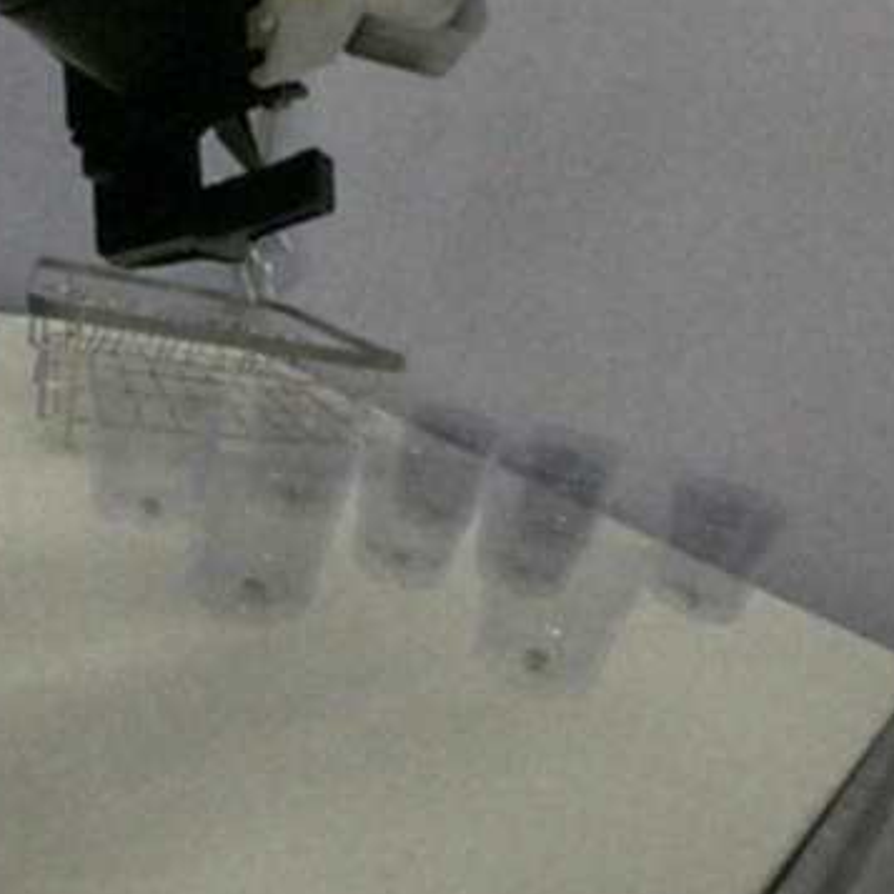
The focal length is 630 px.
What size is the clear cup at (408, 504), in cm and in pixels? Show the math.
Physical size ~ 11.4 cm
Opposite edges: (383, 583), (435, 426)
Size in pixels = sqrt((435 - 383)**2 + (583 - 426)**2) = 165 px
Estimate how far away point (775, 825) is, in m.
0.263
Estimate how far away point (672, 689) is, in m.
0.348
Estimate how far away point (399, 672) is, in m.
0.306
